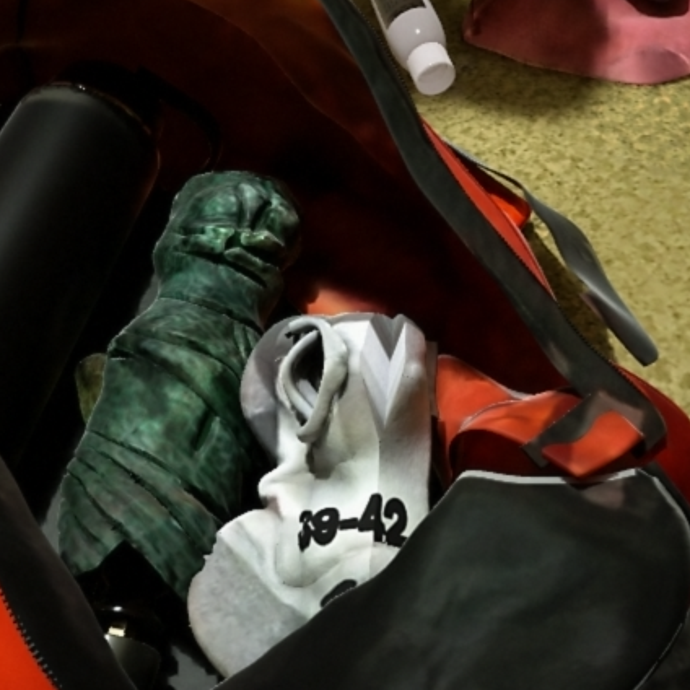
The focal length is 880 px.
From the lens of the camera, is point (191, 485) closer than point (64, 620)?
No

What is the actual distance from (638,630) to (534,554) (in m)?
0.044

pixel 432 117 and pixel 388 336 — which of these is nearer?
pixel 388 336

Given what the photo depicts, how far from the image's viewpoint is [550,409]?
30.1 cm

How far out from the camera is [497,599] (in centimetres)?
25.9

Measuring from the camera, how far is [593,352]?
30.4 cm

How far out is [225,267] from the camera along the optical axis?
382 millimetres

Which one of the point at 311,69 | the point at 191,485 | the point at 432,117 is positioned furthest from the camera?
the point at 432,117

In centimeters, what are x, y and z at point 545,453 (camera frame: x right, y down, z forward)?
(6.5, 3.5, 28.4)

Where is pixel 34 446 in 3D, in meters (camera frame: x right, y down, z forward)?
(-0.135, 0.044, 0.388)

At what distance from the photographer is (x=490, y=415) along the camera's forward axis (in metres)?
0.303

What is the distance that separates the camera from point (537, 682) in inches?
8.78

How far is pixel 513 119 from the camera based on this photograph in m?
0.522

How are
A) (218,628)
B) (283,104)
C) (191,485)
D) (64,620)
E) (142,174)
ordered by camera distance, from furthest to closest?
1. (283,104)
2. (142,174)
3. (191,485)
4. (218,628)
5. (64,620)

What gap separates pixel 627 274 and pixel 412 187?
11.9 centimetres

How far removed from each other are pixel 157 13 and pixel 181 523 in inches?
11.19

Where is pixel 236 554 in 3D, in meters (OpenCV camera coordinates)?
(-0.039, 0.075, 0.318)

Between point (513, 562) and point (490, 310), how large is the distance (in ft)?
0.605

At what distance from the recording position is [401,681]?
0.806 ft

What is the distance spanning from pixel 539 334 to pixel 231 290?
14.0 cm

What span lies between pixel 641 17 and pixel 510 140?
14.2 centimetres

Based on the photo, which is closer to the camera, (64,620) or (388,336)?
(64,620)

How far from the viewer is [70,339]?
0.382 meters
